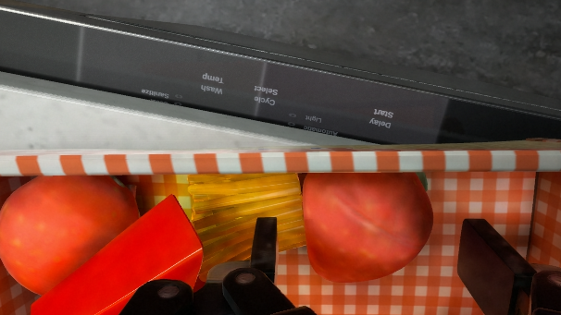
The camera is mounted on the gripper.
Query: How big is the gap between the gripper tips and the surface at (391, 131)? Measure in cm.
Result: 12.1 centimeters
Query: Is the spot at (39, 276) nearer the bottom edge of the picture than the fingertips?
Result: Yes
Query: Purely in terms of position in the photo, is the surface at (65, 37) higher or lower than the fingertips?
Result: Higher
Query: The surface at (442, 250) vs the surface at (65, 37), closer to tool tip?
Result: The surface at (442, 250)
